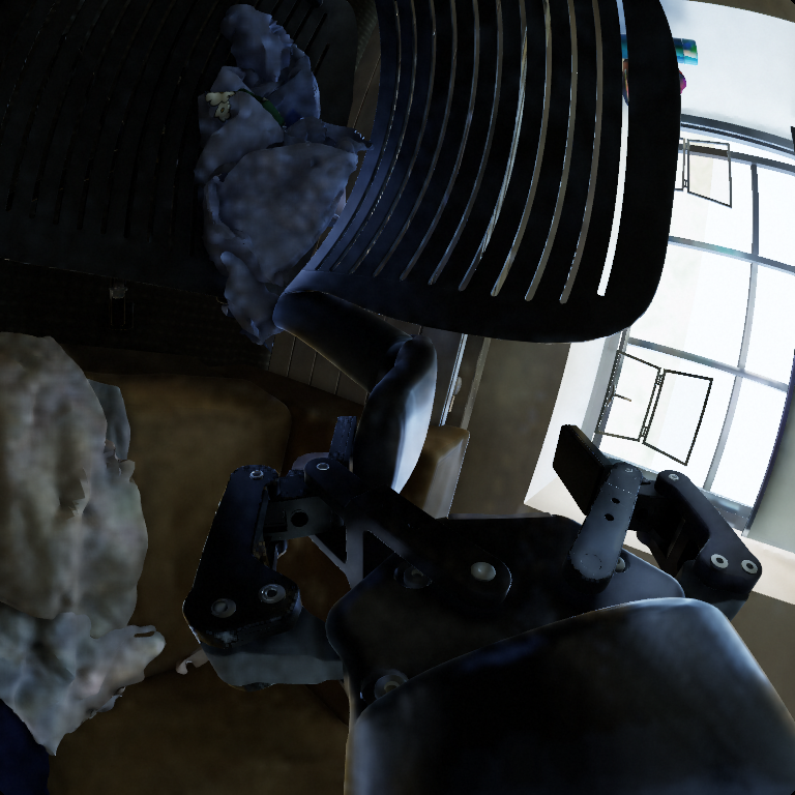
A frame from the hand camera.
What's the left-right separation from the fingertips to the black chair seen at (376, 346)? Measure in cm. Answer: 4.0 cm left
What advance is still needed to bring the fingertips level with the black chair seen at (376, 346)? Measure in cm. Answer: approx. 14.1 cm
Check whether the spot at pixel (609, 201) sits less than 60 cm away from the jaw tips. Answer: yes
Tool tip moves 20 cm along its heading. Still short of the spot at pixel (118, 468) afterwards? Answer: no
